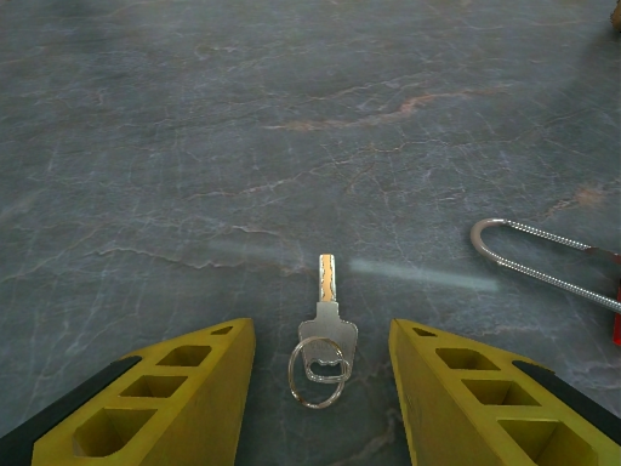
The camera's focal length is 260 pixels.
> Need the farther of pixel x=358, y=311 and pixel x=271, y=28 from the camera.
Pixel x=271, y=28.
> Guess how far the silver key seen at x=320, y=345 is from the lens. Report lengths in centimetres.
10.1 cm.
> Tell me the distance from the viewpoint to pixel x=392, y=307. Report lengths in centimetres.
11.0 cm.
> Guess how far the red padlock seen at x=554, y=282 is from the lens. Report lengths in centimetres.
10.2 cm.
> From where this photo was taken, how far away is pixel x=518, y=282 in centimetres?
11.5 cm.
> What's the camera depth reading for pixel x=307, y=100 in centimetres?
18.9 cm.
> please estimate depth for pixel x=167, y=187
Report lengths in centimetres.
14.8 cm.
